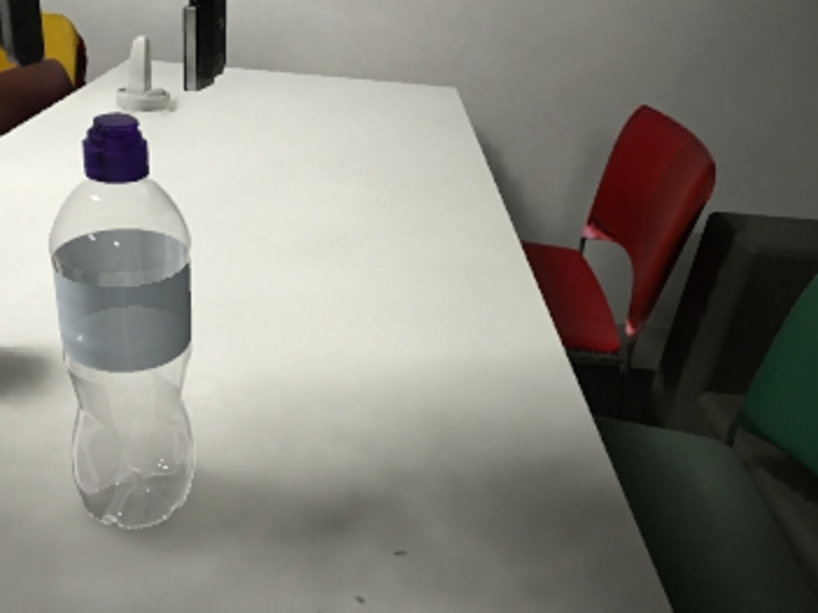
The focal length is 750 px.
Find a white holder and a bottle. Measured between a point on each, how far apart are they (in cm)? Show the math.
White holder: at (140, 75), depth ≈ 130.9 cm
Bottle: at (122, 257), depth ≈ 36.5 cm
Difference in the image plane ≈ 43.4 cm
Depth difference = 130.9 - 36.5 = 94.4 cm
Distance = √(difference in the image plane² + depth difference²) = √(43.4² + 94.4²) = 103.9 cm
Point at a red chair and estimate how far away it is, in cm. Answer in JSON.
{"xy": [628, 203], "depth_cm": 150.3}
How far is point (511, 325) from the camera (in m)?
0.722
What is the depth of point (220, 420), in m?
0.559
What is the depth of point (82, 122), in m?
1.227
